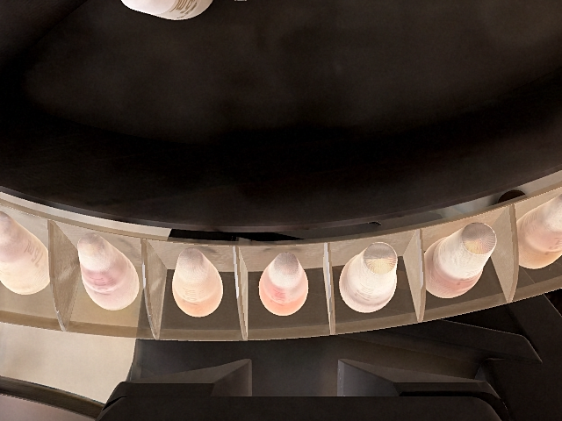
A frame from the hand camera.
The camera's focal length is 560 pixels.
<question>For this image, determine the depth of the spot at pixel (8,80).</question>
<answer>About 22.8 cm from the camera.</answer>
<question>Where along the depth axis is the coral polish bottle near (289,284), counting from the camera?</question>
<answer>Approximately 19.8 cm.</answer>
<question>What is the depth value of the pale pink polish bottle near (116,290)?</question>
<answer>Close to 22.6 cm.</answer>
<question>What's the distance to the spot at pixel (90,55) from the camera position?</question>
<answer>22.4 cm.</answer>
<question>Depth to the spot at pixel (98,125), please.</question>
<answer>It's about 23.6 cm away.</answer>
